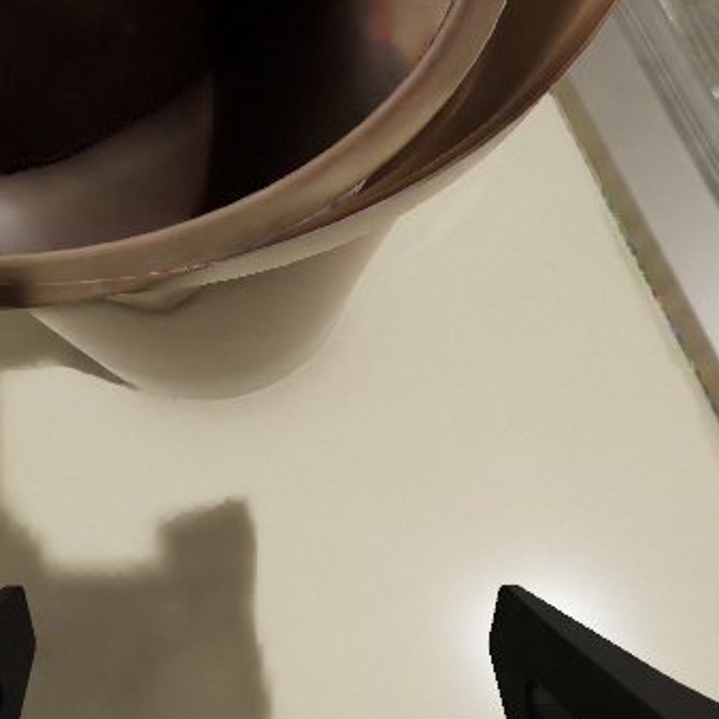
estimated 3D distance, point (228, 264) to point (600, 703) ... 0.068 metres.
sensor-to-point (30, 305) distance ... 0.071 metres.
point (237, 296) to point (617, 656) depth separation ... 0.036 metres.
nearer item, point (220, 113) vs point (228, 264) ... Point (228, 264).
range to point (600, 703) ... 0.078 metres.
